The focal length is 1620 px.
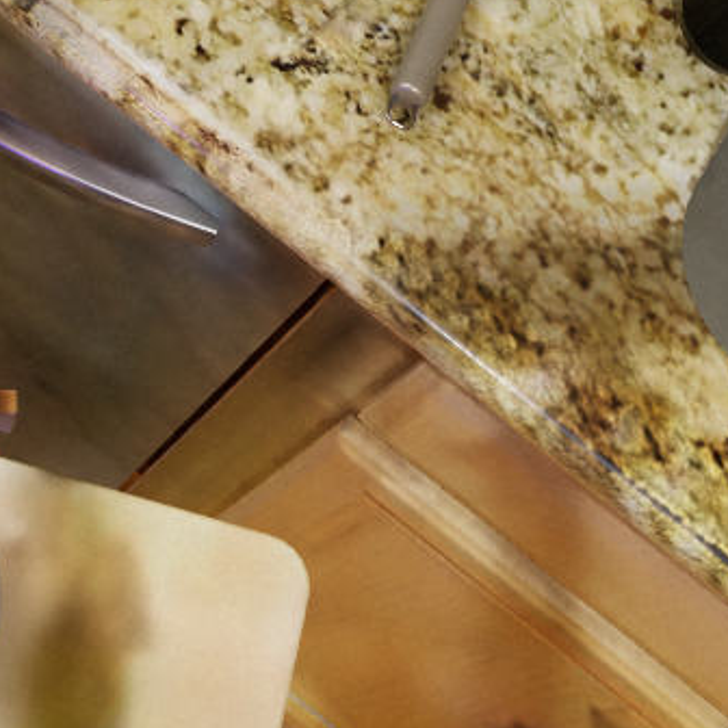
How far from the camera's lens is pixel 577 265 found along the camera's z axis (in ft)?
2.659

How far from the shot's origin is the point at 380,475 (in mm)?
994

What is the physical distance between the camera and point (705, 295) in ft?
3.716

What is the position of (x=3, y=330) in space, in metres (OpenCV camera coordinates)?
(-0.248, -0.024, 1.139)

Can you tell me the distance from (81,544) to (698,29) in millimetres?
418

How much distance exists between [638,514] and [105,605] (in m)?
0.256

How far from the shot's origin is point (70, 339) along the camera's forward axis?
1086 millimetres

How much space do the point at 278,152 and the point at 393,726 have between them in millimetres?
726

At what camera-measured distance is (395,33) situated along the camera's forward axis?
2.666 feet

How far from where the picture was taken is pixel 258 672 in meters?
0.732

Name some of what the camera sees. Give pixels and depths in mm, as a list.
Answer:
- metal wire utensil (440, 20): 798 mm

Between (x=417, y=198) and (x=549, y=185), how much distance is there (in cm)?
7.5

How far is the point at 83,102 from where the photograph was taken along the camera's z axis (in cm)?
83.2

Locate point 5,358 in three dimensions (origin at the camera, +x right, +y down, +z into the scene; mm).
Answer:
(-254, -5, 1179)

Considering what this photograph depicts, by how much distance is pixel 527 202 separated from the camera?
0.811 metres
